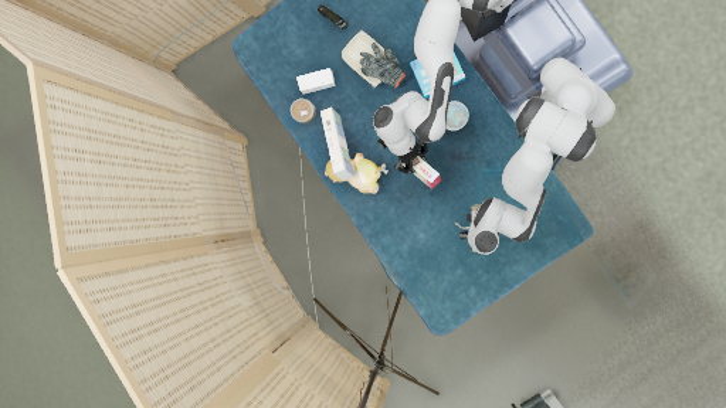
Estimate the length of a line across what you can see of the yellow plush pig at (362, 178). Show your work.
Physical size ≈ 10.6 cm
Edges: (358, 188), (370, 161)
Size in pixels = √((370 - 358)² + (188 - 161)²) = 30 px
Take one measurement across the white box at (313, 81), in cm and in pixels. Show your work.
Physical size ≈ 12.8 cm
Edges: (299, 85), (332, 76)
Size in pixels = √((332 - 299)² + (85 - 76)²) = 34 px
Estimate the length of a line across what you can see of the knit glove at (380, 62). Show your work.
Physical size ≈ 17.5 cm
Edges: (360, 54), (405, 72)
Size in pixels = √((405 - 360)² + (72 - 54)²) = 48 px
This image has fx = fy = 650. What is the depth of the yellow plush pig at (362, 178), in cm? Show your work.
Depth = focal length · physical size / size in pixels = 650 · 10.6 / 30 = 229.7 cm
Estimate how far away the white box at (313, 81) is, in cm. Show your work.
Depth = focal length · physical size / size in pixels = 650 · 12.8 / 34 = 244.7 cm
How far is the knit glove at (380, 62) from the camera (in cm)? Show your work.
Depth = focal length · physical size / size in pixels = 650 · 17.5 / 48 = 237.0 cm
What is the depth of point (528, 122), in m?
1.70
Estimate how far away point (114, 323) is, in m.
1.59
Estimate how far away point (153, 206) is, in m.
2.07
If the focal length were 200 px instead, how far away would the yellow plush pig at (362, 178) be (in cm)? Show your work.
Depth = focal length · physical size / size in pixels = 200 · 10.6 / 30 = 70.7 cm
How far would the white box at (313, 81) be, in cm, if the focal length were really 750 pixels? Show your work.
Depth = focal length · physical size / size in pixels = 750 · 12.8 / 34 = 282.4 cm
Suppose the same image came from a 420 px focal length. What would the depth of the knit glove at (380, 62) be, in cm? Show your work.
Depth = focal length · physical size / size in pixels = 420 · 17.5 / 48 = 153.1 cm
